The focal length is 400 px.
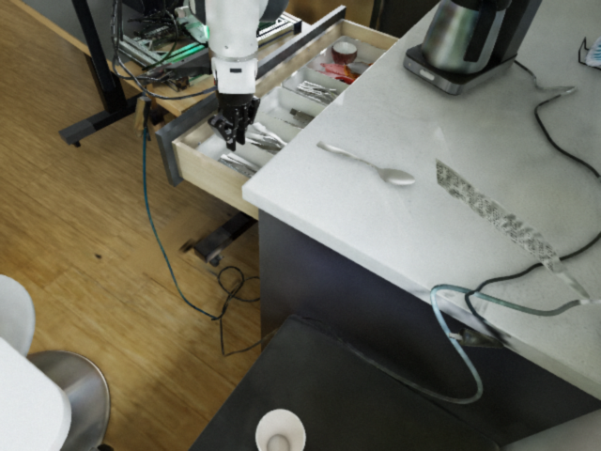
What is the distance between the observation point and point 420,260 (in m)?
0.64

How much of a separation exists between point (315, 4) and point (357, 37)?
468 millimetres

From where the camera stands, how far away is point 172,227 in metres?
1.77

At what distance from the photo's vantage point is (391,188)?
0.73 metres

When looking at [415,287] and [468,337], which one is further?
[415,287]

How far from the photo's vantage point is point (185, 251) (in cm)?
170.0

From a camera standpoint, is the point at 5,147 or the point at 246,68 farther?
the point at 5,147

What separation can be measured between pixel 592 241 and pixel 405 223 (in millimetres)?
313

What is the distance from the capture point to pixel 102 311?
1.51m

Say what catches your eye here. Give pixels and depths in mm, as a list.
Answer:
- steel coffee carafe [477, 30]: 805 mm
- steel spoon [389, 175]: 750 mm

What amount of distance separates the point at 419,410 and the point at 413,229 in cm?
43.7

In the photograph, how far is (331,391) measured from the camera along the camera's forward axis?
87.1 centimetres

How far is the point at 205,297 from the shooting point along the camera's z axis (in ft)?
5.17

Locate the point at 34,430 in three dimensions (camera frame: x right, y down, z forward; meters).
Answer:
(-0.402, 0.310, 0.607)

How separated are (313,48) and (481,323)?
931 mm

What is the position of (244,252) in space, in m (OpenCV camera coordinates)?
(-0.239, 0.114, 1.718)

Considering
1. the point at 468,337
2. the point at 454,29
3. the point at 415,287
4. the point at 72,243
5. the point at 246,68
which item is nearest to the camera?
the point at 468,337

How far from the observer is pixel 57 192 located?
1.85 meters
